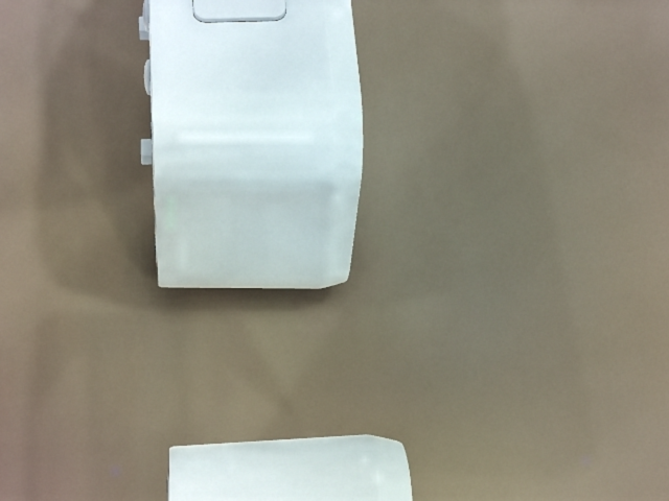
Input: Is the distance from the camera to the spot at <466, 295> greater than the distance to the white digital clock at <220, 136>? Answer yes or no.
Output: yes
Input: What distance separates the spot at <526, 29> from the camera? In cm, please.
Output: 48.4 cm
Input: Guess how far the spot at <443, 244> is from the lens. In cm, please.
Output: 44.0 cm
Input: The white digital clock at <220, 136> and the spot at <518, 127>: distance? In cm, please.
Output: 12.0 cm
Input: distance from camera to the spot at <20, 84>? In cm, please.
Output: 45.8 cm
